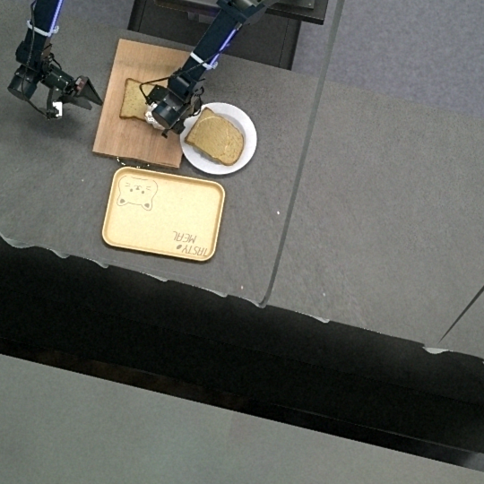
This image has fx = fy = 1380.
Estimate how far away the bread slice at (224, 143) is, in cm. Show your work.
True size ≈ 15.0 cm
Edges: (194, 123), (241, 154)
Apparent size = √((241 - 194)² + (154 - 123)²) = 56 px
Depth = focal length × true size / apparent size = 1380 × 15.0 / 56 = 369.6 cm
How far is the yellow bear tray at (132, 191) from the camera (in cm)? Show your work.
True size ≈ 29.5 cm
Edges: (107, 204), (219, 223)
Apparent size = √((219 - 107)² + (223 - 204)²) = 114 px
Depth = focal length × true size / apparent size = 1380 × 29.5 / 114 = 357.1 cm
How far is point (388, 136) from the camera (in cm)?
373.9
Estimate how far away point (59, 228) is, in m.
3.575
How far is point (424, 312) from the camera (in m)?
3.604
